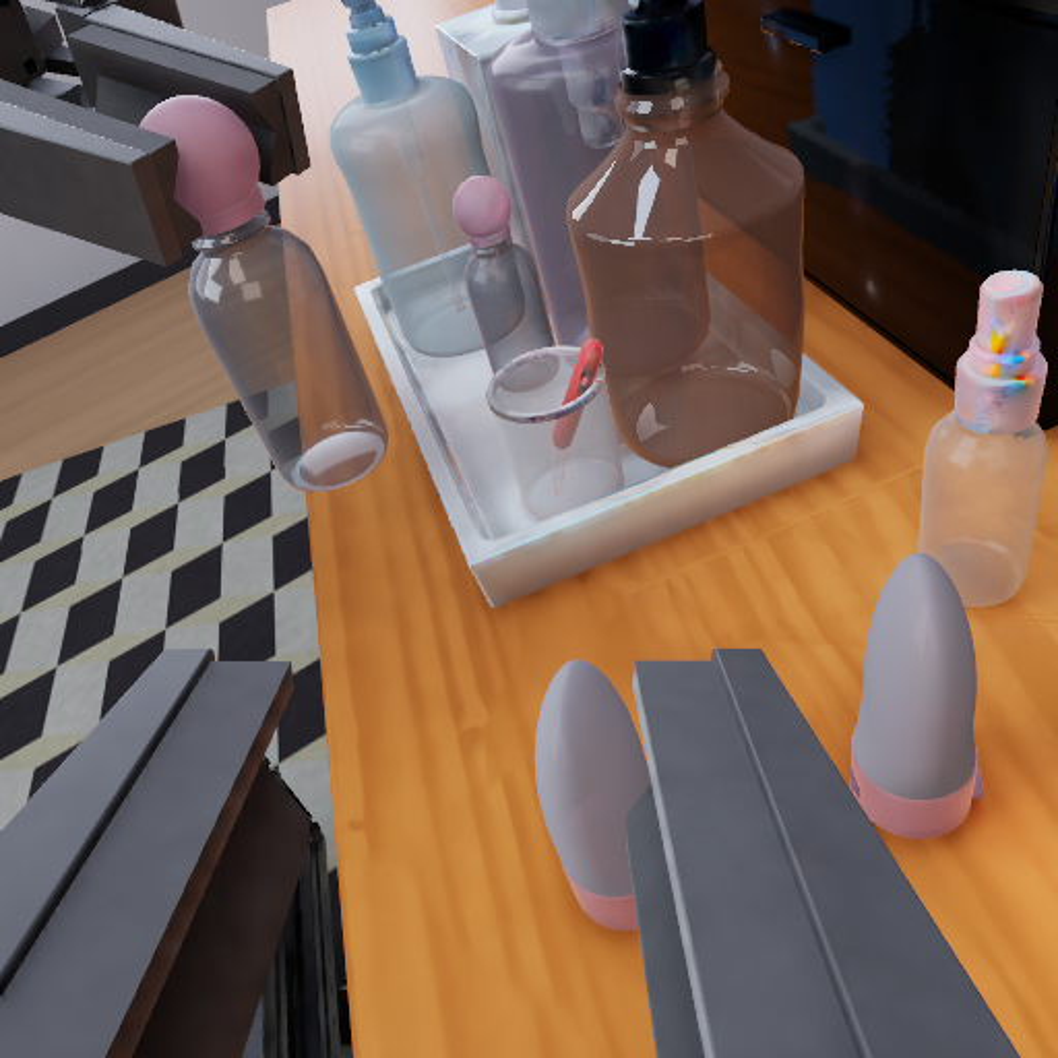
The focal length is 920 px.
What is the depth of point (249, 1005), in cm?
7.3
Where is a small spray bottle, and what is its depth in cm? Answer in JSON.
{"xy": [984, 556], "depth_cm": 27.8}
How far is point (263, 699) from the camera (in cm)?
8.0
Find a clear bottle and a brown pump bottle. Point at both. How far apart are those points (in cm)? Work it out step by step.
Clear bottle: pixel (253, 315), depth ≈ 20.6 cm
Brown pump bottle: pixel (707, 224), depth ≈ 28.5 cm
Gap in the image plane ≈ 12.7 cm
Depth gap = 28.5 − 20.6 = 7.9 cm
Total distance = √(gap in the image plane² + depth gap²) = √(12.7² + 7.9²) = 15.0 cm
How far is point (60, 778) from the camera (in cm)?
6.9
